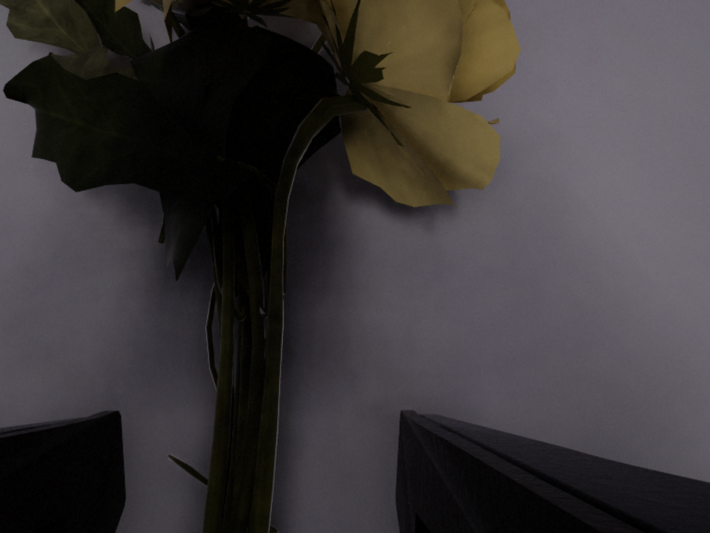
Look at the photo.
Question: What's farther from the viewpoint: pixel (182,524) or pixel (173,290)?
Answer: pixel (173,290)

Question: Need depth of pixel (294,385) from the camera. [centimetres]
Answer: 10.7

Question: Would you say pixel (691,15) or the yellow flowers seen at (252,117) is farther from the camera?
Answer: pixel (691,15)

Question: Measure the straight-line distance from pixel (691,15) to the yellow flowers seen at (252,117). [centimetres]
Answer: 18.1

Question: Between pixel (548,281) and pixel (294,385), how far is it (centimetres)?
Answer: 6.8

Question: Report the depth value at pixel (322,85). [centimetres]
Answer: 11.4

